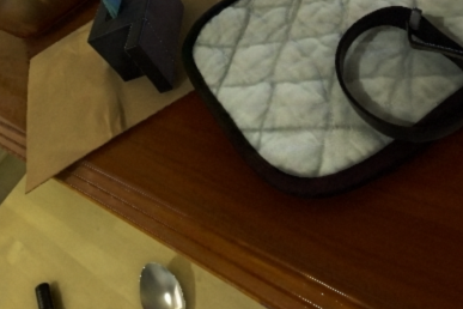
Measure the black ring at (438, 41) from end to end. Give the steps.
True size ≈ 6.6 cm
Opposite edges: (350, 27), (461, 126)
Apparent size = √((461 - 350)² + (126 - 27)²) = 149 px
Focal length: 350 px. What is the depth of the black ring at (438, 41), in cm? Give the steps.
Depth = focal length · true size / apparent size = 350 · 6.6 / 149 = 15.5 cm
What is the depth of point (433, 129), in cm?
13.7
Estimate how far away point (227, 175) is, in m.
0.193
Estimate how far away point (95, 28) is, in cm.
24.3
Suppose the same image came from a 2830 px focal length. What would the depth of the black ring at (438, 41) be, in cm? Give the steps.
Depth = focal length · true size / apparent size = 2830 · 6.6 / 149 = 125.4 cm
